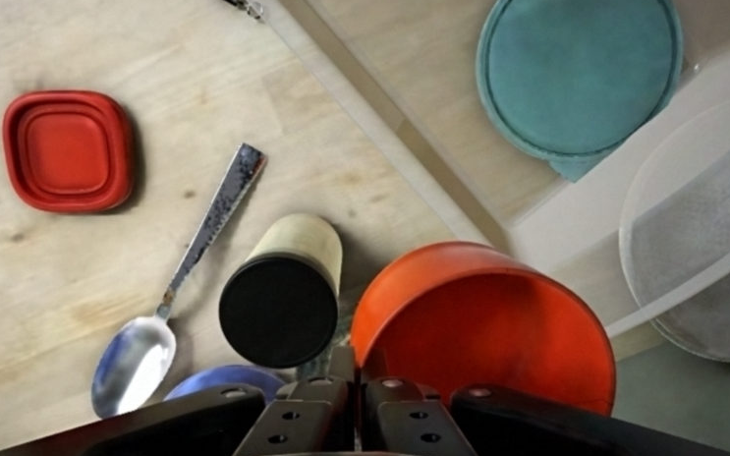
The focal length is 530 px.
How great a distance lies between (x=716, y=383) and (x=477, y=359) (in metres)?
0.179

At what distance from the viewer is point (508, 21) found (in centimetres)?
28.3

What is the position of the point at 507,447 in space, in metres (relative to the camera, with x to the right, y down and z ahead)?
(0.029, 0.045, 0.109)

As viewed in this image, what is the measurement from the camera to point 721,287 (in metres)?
0.315

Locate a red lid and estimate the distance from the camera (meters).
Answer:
(96, 147), 0.297 meters

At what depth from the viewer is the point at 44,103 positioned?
0.291 metres

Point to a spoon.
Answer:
(138, 342)

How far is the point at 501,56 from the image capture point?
287 mm

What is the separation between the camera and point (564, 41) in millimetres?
286

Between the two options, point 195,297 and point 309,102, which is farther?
point 195,297

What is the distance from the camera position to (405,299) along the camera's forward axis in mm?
139

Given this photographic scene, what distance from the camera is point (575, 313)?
15.5 cm

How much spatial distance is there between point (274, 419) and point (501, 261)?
0.083 meters

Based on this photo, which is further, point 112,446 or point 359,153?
point 359,153

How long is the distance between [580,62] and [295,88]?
15.7 cm

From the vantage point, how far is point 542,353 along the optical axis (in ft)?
0.614

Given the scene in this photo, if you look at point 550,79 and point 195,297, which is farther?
point 195,297

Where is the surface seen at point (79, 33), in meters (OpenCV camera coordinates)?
(-0.156, -0.106, 0.291)

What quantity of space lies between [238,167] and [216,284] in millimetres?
74

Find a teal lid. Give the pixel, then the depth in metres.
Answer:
[611,77], 0.290 metres
